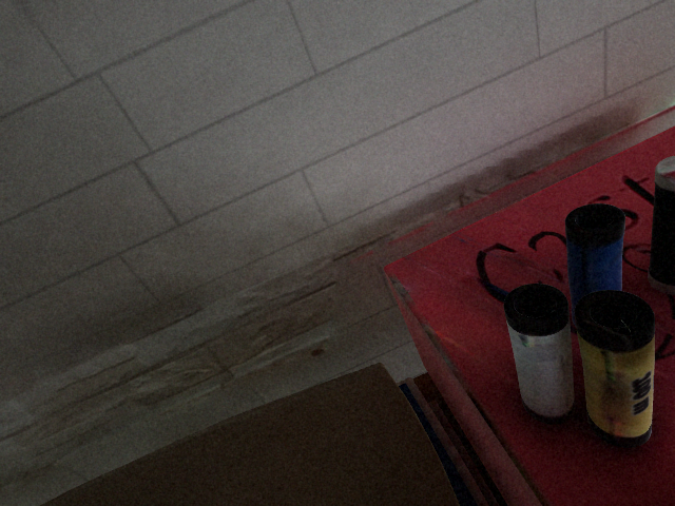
Operator: Give the depth of the white thread spool at column 540, row 303 relative to the camera. [m] A rough figure will do. Reply in plain English.
Robot: The white thread spool at column 540, row 303 sits about 0.14 meters away.
Operator: Give the depth of the yellow thread spool at column 615, row 376 relative to the camera. [m] A rough figure will do. Reply in plain English.
Robot: The yellow thread spool at column 615, row 376 sits about 0.12 meters away.
Operator: Give the depth of the point at column 97, row 470 relative to the camera. [m] A rough figure will do. Reply in plain English.
Robot: The point at column 97, row 470 sits about 0.43 meters away.
Operator: Give the depth of the point at column 505, row 355 relative to the camera. [m] A rough figure will do. Reply in plain English.
Robot: The point at column 505, row 355 sits about 0.18 meters away.
Operator: Give the depth of the point at column 287, row 229 relative to the camera. [m] A rough figure will do. Reply in plain English.
Robot: The point at column 287, row 229 sits about 0.34 meters away.
Operator: Give the depth of the point at column 370, row 166 relative to the camera. [m] A rough figure will do. Reply in plain English.
Robot: The point at column 370, row 166 sits about 0.32 meters away.
